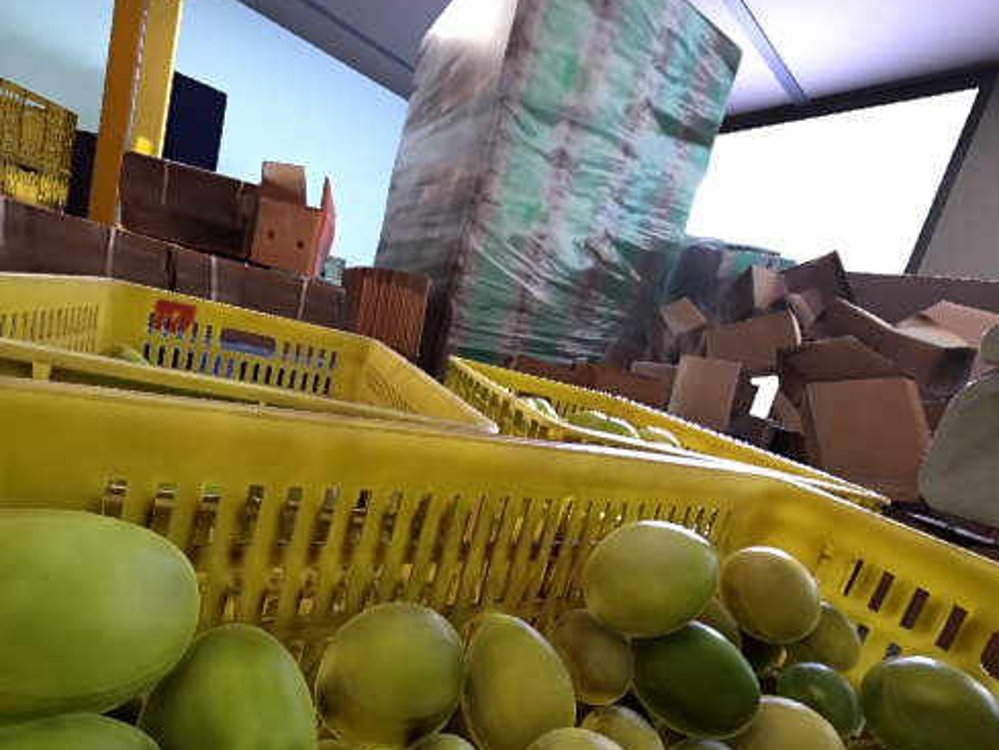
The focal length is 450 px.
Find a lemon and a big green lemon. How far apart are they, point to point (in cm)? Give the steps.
Lemon: at (530, 683), depth ≈ 19.7 cm
Big green lemon: at (70, 632), depth ≈ 11.3 cm
Difference in the image plane ≈ 14.4 cm
Depth difference = 19.7 - 11.3 = 8.4 cm
Distance = √(difference in the image plane² + depth difference²) = √(14.4² + 8.4²) = 16.7 cm
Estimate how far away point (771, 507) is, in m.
0.35
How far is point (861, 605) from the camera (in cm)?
30.1
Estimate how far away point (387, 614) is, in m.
0.20
